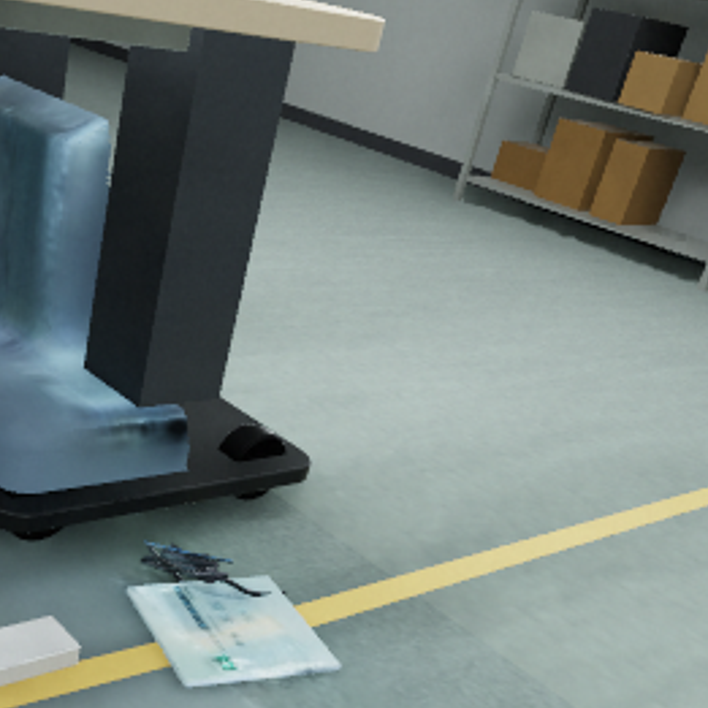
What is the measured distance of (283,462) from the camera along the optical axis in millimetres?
1688

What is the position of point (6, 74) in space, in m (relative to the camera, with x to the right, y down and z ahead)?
(-0.527, -0.419, 1.626)

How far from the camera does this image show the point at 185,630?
1290 millimetres

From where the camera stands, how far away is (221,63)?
1.283 m

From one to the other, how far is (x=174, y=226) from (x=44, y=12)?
45.0cm

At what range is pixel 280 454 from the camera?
5.615 feet

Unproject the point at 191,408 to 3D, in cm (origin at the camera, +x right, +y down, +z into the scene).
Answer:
(-27.9, 9.3, 180.6)

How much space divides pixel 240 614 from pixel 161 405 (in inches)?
11.87

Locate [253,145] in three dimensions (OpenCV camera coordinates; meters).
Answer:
(-0.129, -0.252, 1.363)

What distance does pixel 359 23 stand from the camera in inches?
35.48

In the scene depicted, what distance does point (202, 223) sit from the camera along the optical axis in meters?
1.350

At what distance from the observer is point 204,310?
55.39 inches

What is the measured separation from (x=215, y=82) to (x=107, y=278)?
29.5 centimetres

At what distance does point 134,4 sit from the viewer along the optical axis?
0.742 meters

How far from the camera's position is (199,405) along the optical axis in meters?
1.826

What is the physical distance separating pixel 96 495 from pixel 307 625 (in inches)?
13.57
